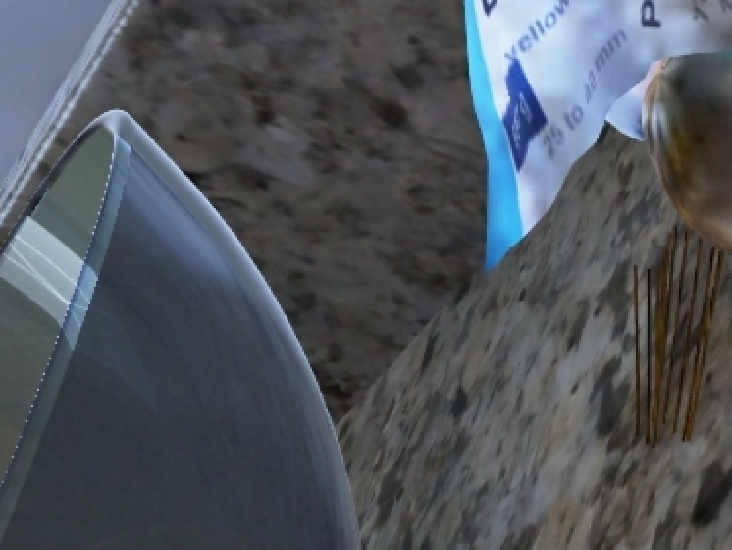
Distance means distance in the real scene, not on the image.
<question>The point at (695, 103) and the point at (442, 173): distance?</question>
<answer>Approx. 18.5 cm.</answer>
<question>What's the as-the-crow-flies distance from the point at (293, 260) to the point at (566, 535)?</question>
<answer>Approx. 15.7 cm.</answer>
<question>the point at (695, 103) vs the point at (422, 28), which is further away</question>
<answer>The point at (422, 28).</answer>
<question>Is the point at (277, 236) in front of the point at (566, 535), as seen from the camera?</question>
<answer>Nope.</answer>
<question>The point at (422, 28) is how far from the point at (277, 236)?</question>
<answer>Approx. 8.5 cm.</answer>
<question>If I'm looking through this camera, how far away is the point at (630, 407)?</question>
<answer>Approx. 43.8 cm.</answer>
